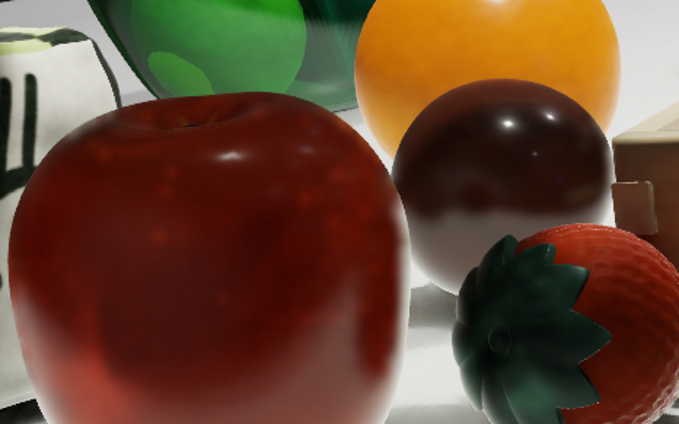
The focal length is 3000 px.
In this picture, how far from the camera is the red toy strawberry at (x=548, y=360)?
A. 12.4 in
B. 21.5 in
B
What's the depth of the red apple at (x=163, y=265) in this frame?
A. 41.5 in
B. 20.9 in
C. 10.6 in
B
Quick one: depth of the spot at (x=423, y=190)?
A. 26.8 in
B. 159.1 in
C. 87.9 in
D. 48.5 in
A
Camera distance of the spot at (x=201, y=105)?
A. 35.8 in
B. 90.8 in
C. 22.5 in
D. 57.0 in
C
Compare the depth of the spot at (x=312, y=212) and the spot at (x=446, y=120); which is closer to the camera?
A. the spot at (x=312, y=212)
B. the spot at (x=446, y=120)
A
Work out how far the spot at (x=411, y=76) is from the camera's viewpoint.
A. 30.8 in
B. 3.7 in
C. 7.4 in
D. 15.1 in
A
Under 13 in from the camera, the spot at (x=493, y=155)?
A. No
B. Yes
A
distance from camera to the spot at (x=142, y=229)?
A. 21.0 in
B. 29.7 in
A
